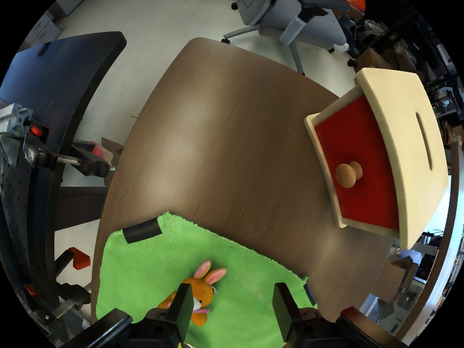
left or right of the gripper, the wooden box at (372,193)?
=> right
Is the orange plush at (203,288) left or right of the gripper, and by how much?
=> 2.9 cm left
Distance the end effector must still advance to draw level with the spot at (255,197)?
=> 8.0 cm
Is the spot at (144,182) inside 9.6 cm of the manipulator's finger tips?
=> no
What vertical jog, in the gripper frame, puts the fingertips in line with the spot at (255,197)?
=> 5.8 cm up
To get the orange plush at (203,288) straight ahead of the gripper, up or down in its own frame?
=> down
